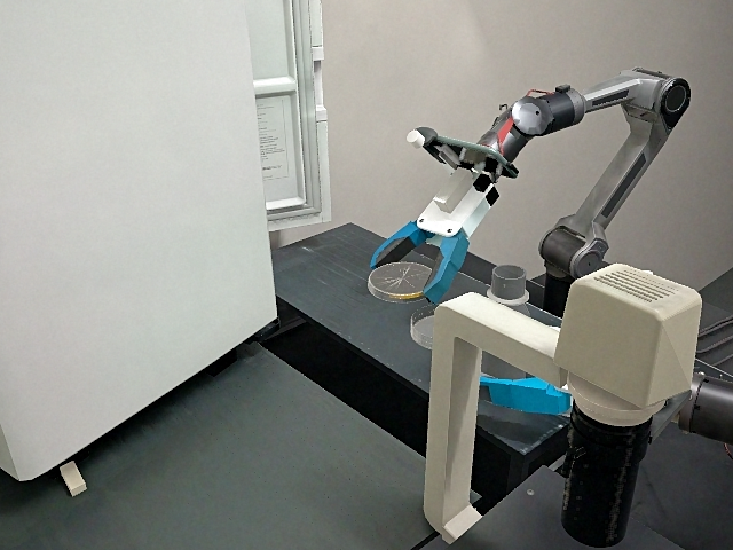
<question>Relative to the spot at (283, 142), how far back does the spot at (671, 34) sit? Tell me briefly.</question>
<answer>by 0.93 meters</answer>
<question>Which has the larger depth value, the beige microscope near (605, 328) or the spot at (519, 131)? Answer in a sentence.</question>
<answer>The spot at (519, 131) is deeper.</answer>
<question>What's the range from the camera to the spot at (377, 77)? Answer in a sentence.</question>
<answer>It's roughly 1.33 meters from the lens.</answer>
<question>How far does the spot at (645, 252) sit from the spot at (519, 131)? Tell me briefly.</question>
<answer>Around 1.52 meters.</answer>
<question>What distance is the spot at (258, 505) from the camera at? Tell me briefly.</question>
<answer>0.68 meters from the camera.</answer>
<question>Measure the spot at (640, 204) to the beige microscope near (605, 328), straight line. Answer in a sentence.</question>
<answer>It comes to 1.94 meters.</answer>
